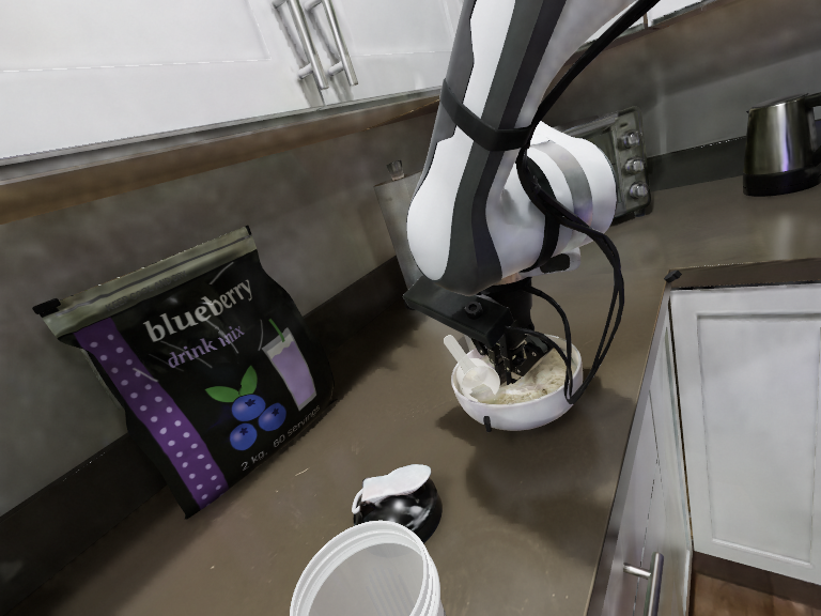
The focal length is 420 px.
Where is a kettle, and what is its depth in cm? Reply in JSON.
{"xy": [765, 147], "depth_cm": 93.6}
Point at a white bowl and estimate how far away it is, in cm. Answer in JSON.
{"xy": [544, 404], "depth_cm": 45.9}
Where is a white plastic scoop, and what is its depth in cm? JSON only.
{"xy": [477, 369], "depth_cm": 55.1}
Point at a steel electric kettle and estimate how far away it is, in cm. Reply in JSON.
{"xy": [763, 181], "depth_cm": 96.1}
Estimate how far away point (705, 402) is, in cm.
88.8
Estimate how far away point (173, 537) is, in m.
0.546
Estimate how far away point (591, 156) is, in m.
0.325
